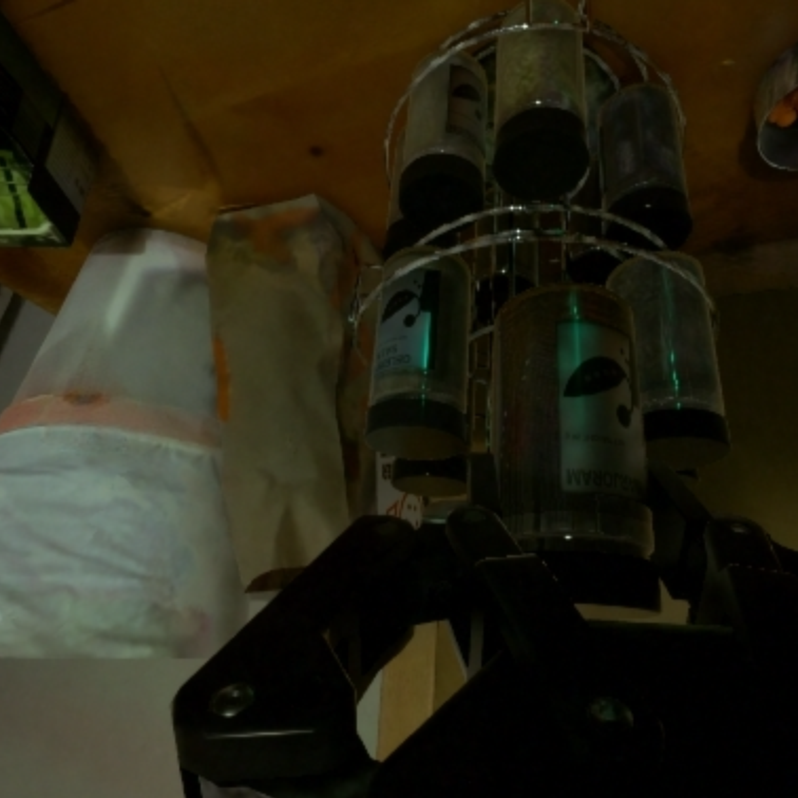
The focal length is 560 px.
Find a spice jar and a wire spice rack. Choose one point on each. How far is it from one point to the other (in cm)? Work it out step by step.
Spice jar: at (526, 89), depth: about 25.7 cm
Wire spice rack: at (488, 58), depth: about 31.8 cm
Gap in the image plane: about 5.5 cm
Depth gap = 31.8 - 25.7 = 6.1 cm
Straight-line distance = sqrt(gap in the image plane^2 + depth gap^2) = sqrt(5.5^2 + 6.1^2) = 8.2 cm
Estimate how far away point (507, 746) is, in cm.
7.1
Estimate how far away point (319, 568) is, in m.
0.10
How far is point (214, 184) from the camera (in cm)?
42.9
